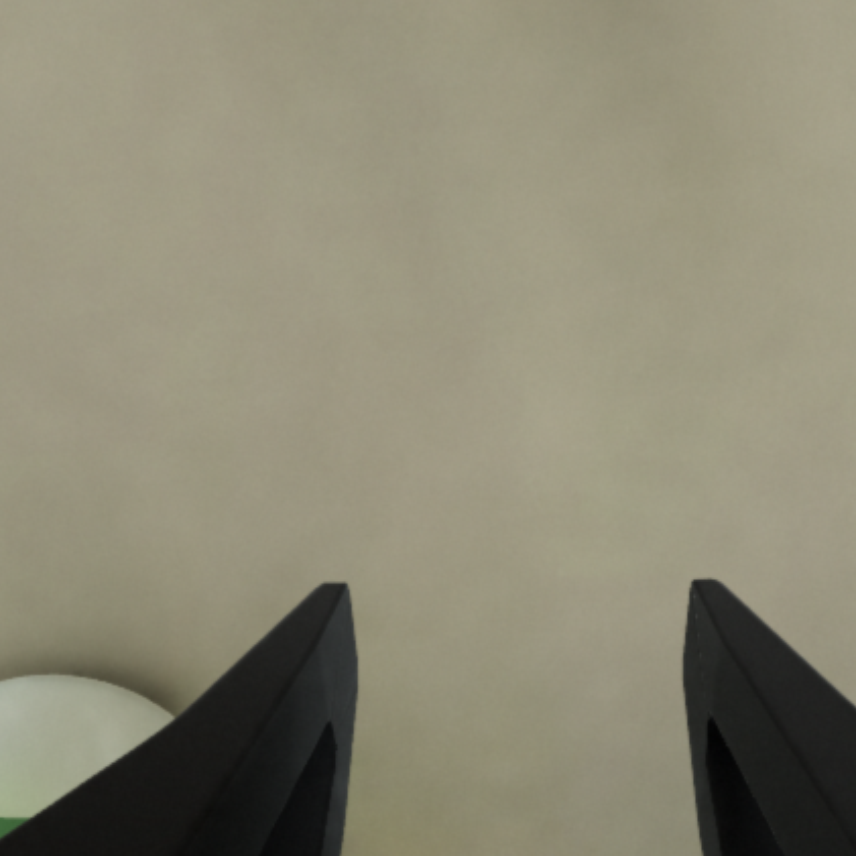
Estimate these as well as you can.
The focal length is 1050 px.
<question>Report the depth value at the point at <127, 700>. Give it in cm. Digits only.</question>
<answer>34.0</answer>
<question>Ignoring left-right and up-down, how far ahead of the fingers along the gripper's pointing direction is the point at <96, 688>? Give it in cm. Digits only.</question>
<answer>16.0</answer>
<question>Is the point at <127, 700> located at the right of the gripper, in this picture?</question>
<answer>No</answer>
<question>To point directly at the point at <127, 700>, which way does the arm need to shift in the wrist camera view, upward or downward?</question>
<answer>down</answer>
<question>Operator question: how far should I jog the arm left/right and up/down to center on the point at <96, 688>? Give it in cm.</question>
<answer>left: 13.9 and down: 17.1</answer>
